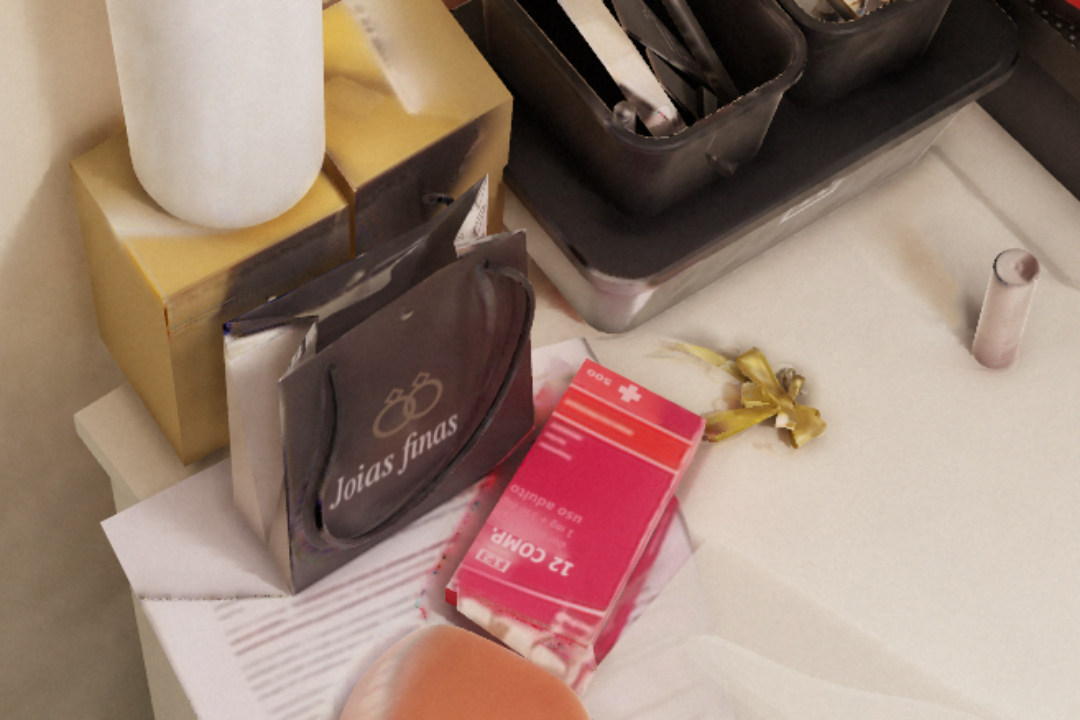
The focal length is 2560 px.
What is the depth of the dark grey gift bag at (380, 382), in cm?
101.0
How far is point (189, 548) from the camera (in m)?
1.024
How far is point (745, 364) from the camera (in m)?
1.070
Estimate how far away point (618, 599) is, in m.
1.027
